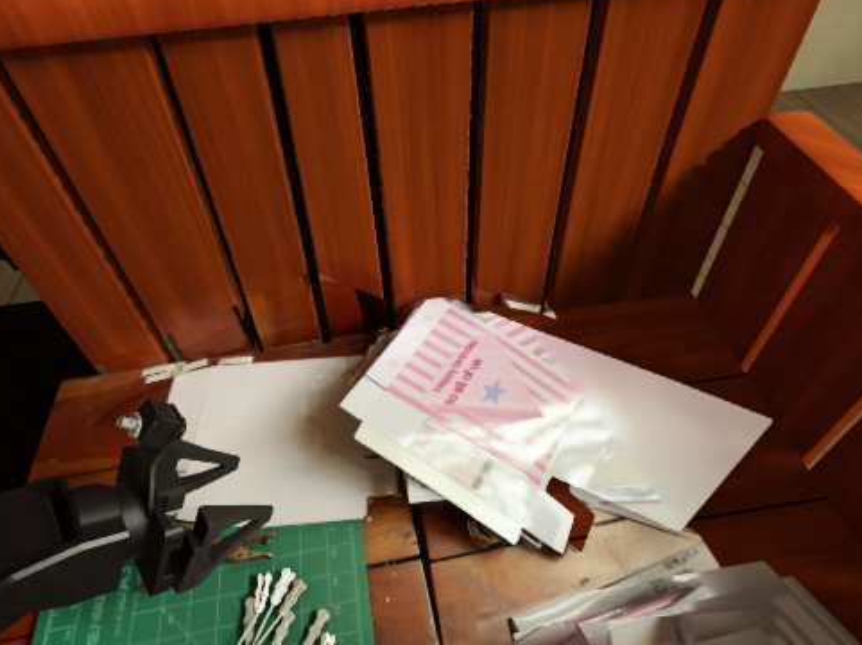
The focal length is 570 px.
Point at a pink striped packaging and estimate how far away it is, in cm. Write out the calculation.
Pixel: (461, 389)
Edge pixels: (364, 376), (703, 503)
Size in the image = sqrt((703 - 364)^2 + (503 - 376)^2) = 362 px
True size: about 35.9 cm
Depth = focal length * true size / size in the image = 570 * 35.9 / 362 = 56.5 cm
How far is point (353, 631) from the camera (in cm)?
50.2
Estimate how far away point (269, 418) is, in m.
0.651
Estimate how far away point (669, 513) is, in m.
0.545
